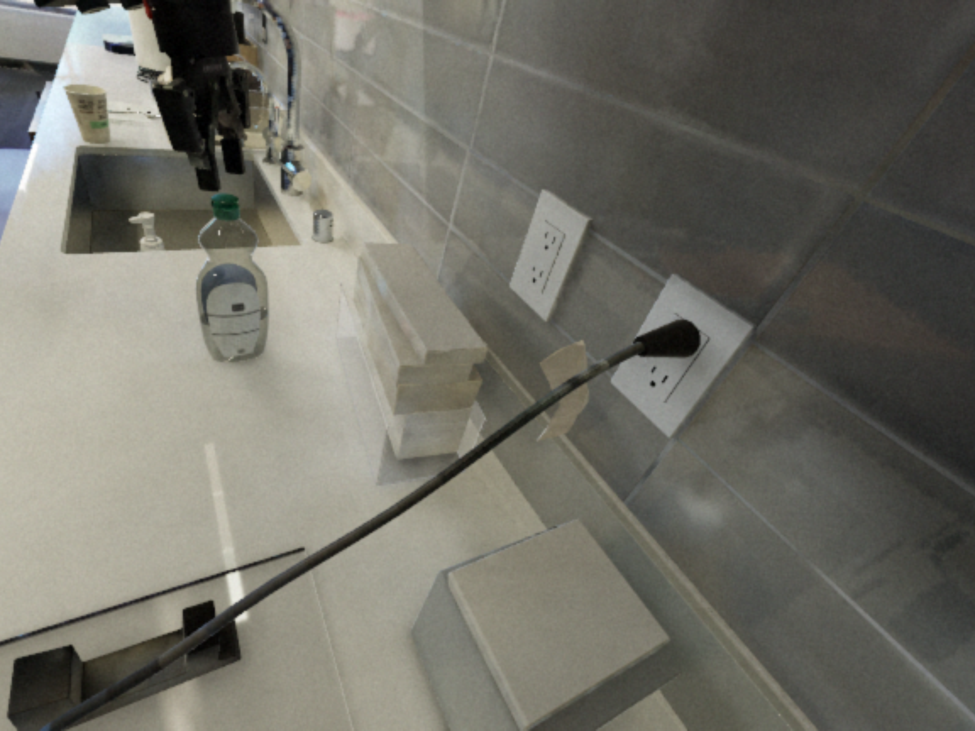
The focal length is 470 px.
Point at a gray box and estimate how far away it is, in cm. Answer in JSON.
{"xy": [554, 643], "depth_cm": 31.6}
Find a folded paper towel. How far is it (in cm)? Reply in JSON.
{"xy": [444, 334], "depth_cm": 50.0}
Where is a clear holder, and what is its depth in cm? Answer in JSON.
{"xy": [386, 450], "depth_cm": 51.0}
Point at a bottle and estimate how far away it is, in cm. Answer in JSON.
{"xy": [232, 291], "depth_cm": 59.1}
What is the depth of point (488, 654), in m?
0.308
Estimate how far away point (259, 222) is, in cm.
137.1
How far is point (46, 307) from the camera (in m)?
0.683
